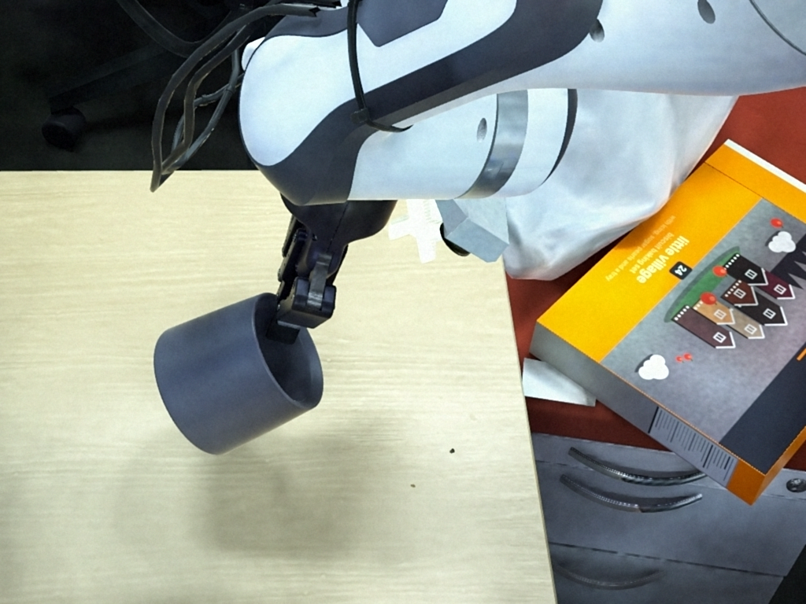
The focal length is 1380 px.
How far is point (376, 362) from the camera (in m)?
1.081
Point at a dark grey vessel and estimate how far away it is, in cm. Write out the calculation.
Position in the image: (219, 355)
Edge pixels: (208, 313), (268, 432)
Size in pixels = √((268 − 208)² + (432 − 313)²) = 133 px
Actual size ≈ 9.1 cm
Depth = focal length × actual size / size in pixels = 1380 × 9.1 / 133 = 94.4 cm
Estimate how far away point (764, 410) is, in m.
1.247
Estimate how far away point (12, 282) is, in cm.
110.4
